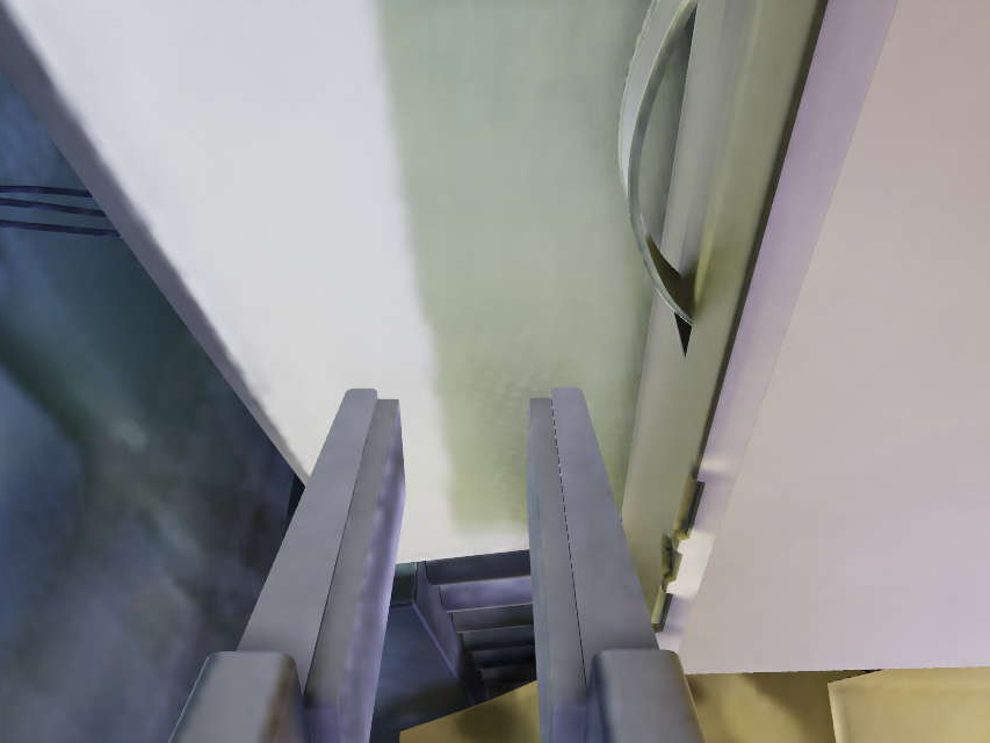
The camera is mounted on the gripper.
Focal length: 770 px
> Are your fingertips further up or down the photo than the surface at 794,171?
The fingertips are further down in the photo.
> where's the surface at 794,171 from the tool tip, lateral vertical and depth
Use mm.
I'd say 55 millimeters right, 29 millimeters up and 40 millimeters forward.
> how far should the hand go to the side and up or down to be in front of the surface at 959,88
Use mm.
Slide 77 millimeters right and 43 millimeters up.
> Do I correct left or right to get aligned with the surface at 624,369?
Should be right.
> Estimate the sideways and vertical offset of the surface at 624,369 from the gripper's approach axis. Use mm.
In the gripper's own frame, pointing the fingers straight at the surface at 624,369 calls for a shift of 51 millimeters right and 71 millimeters down.
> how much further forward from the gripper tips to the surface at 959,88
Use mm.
36 millimeters.
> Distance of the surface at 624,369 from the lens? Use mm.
Its depth is about 271 millimeters.
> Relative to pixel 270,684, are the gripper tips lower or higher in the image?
In the image, the gripper tips appear higher than pixel 270,684.
